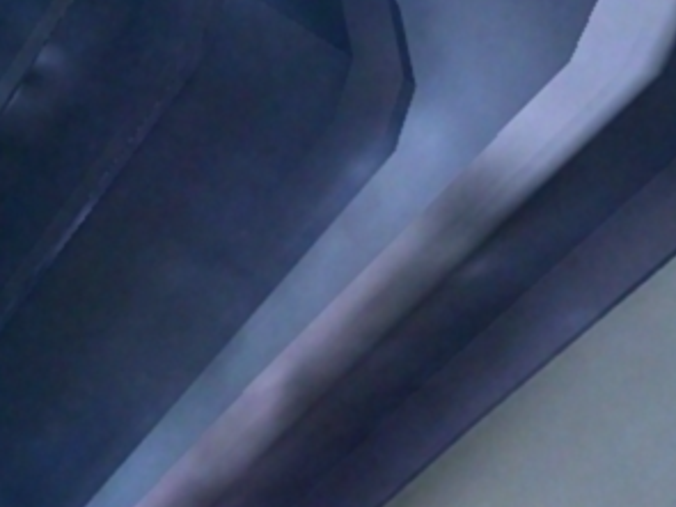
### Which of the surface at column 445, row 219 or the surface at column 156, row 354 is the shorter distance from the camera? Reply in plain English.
Should be the surface at column 445, row 219.

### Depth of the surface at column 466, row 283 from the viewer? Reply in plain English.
Somewhere near 24.4 cm.

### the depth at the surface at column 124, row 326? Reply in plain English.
It's about 27.5 cm away.

